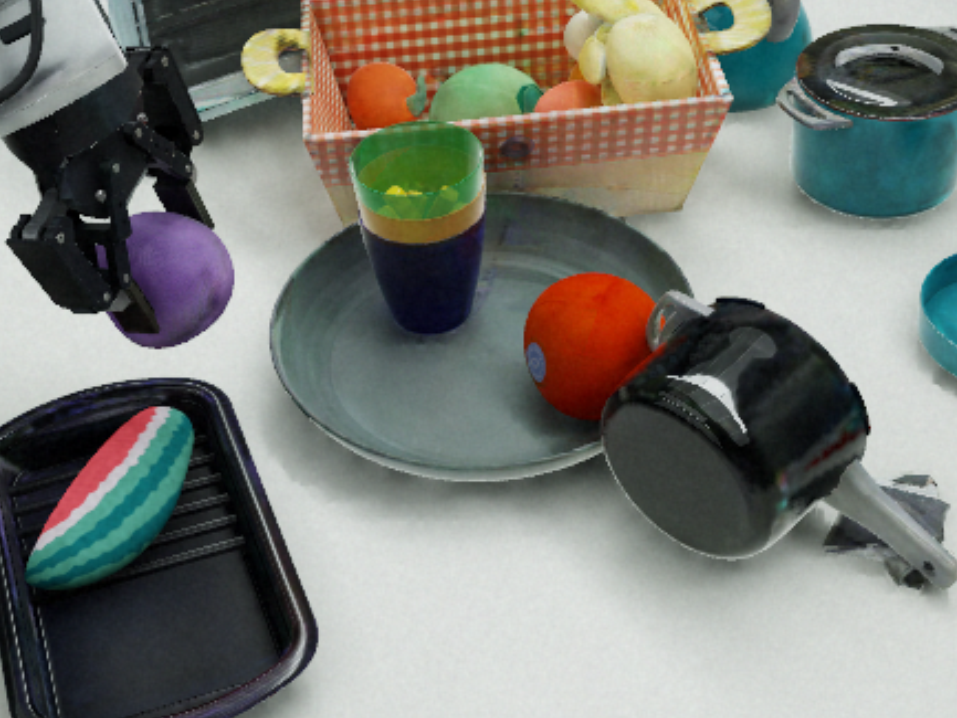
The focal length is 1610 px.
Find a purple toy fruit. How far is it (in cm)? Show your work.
Location: (186, 252)
Opposite edges: (158, 349), (190, 218)
Apparent size = sqrt((190 - 158)^2 + (349 - 218)^2) = 135 px
True size ≈ 7.2 cm
Distance = focal length * true size / apparent size = 1610 * 7.2 / 135 = 85.9 cm
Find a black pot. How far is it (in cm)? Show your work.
Location: (670, 429)
Opposite edges: (775, 542), (804, 331)
Apparent size = sqrt((804 - 775)^2 + (542 - 331)^2) = 213 px
True size ≈ 10.5 cm
Distance = focal length * true size / apparent size = 1610 * 10.5 / 213 = 79.4 cm
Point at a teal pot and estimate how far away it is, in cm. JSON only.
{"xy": [887, 162], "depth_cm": 99.5}
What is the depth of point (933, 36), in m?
1.036
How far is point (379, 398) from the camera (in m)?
0.946
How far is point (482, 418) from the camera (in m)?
0.924
